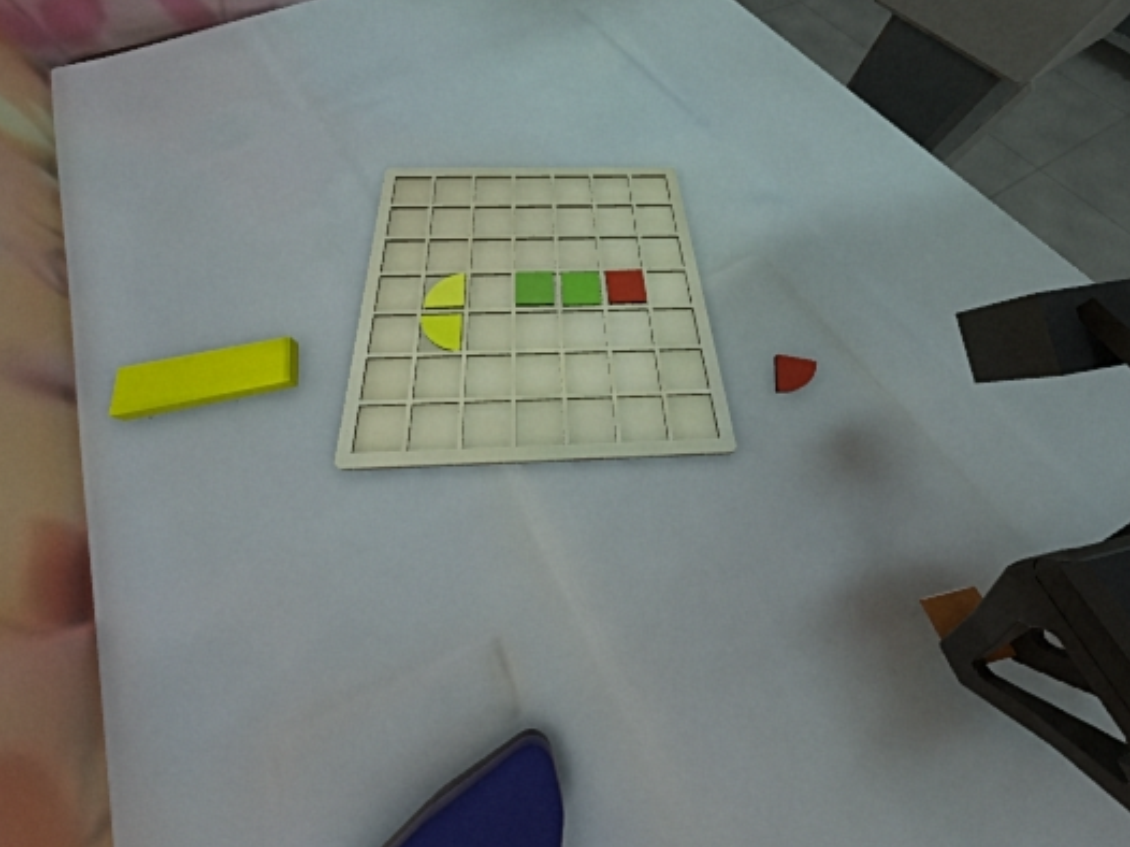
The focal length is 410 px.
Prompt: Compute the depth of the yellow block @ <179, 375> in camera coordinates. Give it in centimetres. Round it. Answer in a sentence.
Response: Relative to the camera, the yellow block @ <179, 375> sits at a depth of 23 centimetres.

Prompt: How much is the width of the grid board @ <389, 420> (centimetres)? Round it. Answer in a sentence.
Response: To fit around the grid board @ <389, 420>, the fingers should spread 22 centimetres.

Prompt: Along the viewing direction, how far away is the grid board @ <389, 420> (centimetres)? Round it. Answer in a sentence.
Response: The range from the camera to the grid board @ <389, 420> is 23 centimetres.

